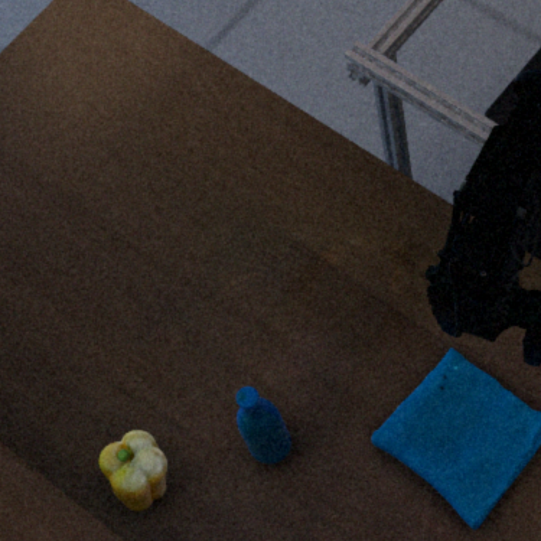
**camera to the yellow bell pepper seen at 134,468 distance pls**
Around 108.3 cm

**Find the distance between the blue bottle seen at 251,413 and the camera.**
Around 103.9 cm

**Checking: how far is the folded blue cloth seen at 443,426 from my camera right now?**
Around 109.2 cm

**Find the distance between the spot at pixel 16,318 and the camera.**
Around 121.4 cm

